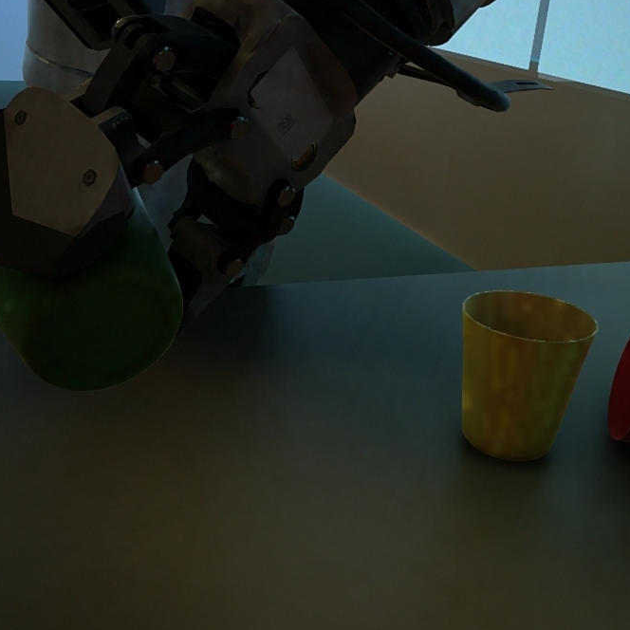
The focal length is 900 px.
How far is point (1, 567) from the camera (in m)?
0.42
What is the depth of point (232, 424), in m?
0.56
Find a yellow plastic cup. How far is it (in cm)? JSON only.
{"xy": [503, 361], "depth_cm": 50.6}
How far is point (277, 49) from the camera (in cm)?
28.2
